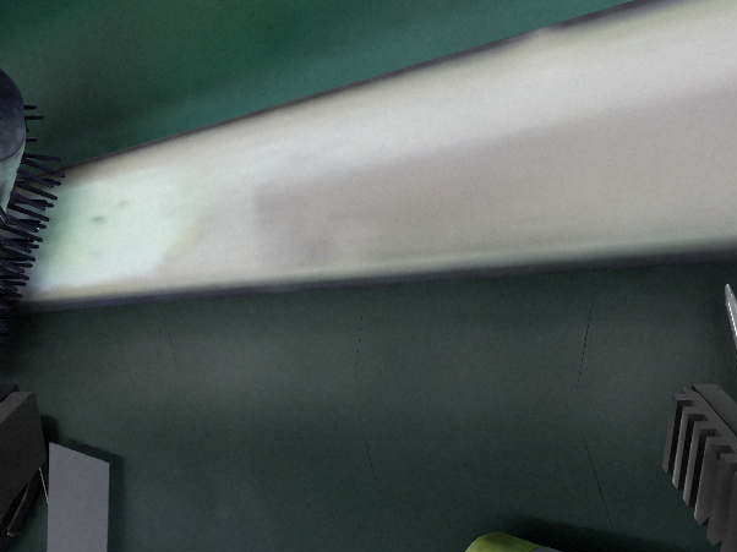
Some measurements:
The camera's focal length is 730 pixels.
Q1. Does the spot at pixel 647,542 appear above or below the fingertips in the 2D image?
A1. Below

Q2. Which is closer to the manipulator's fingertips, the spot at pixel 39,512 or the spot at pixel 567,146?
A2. The spot at pixel 567,146

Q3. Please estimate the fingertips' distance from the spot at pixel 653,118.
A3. Roughly 96 millimetres

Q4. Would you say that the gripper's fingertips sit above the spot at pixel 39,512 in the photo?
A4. Yes

